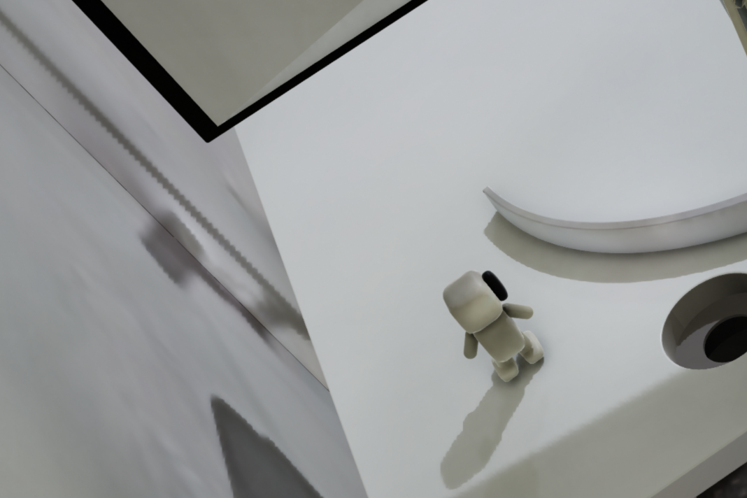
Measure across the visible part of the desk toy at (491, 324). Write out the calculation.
Physical size ≈ 4.2 cm
Edge pixels: (465, 334), (532, 309)
Size in pixels = √((532 − 465)² + (334 − 309)²) = 72 px
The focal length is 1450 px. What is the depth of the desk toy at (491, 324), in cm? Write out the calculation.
Depth = focal length × physical size / size in pixels = 1450 × 4.2 / 72 = 84.6 cm
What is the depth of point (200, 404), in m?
1.361
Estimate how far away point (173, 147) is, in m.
1.964
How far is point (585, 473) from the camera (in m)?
0.765
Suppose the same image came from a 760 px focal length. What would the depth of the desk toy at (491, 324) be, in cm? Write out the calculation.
Depth = focal length × physical size / size in pixels = 760 × 4.2 / 72 = 44.3 cm
